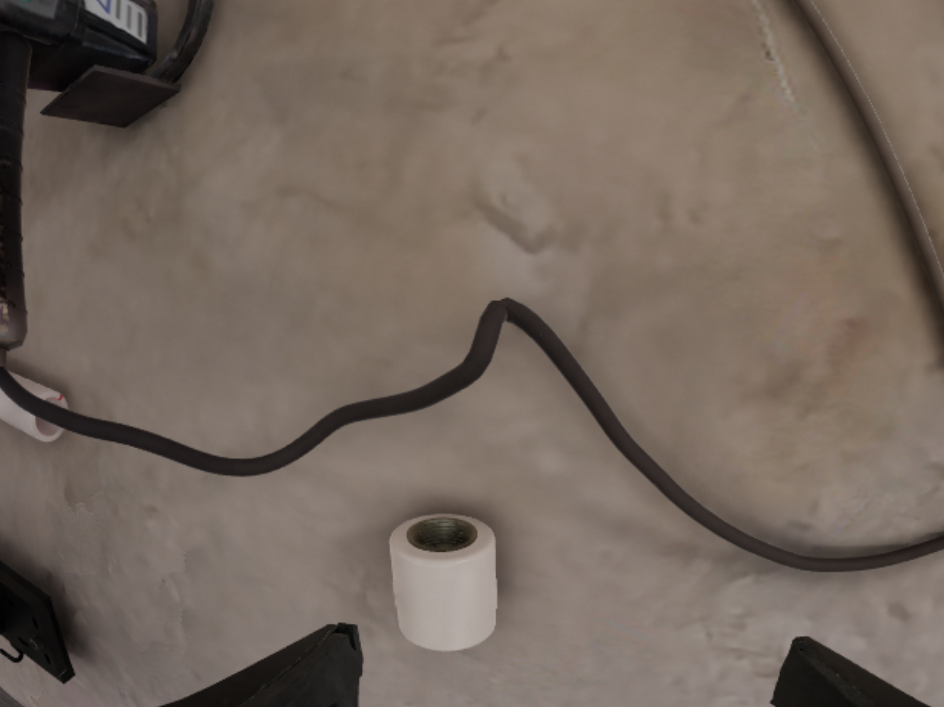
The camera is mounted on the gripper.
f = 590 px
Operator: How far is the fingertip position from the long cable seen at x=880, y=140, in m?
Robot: The gap from the gripper tips to the long cable seen at x=880, y=140 is around 0.205m.
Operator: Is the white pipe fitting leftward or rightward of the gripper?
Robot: To line up with the white pipe fitting, the gripper must shift left.
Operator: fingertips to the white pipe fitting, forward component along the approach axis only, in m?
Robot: The approach depth from the fingertips to the white pipe fitting is about 0.107m.
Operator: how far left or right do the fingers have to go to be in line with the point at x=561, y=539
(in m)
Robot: The side-to-side move that centers the gripper on the point at x=561, y=539 is 0.005m left.
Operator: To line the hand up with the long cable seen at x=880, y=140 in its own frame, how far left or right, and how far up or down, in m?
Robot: In the tool frame, pointing the fingers straight at the long cable seen at x=880, y=140 calls for a shift of 0.114m right and 0.100m up.
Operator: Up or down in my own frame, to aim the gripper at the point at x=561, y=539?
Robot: In the gripper frame, pointing straight at the point at x=561, y=539 requires the gripper to move down.
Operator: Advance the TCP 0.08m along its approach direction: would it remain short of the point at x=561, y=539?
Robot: yes
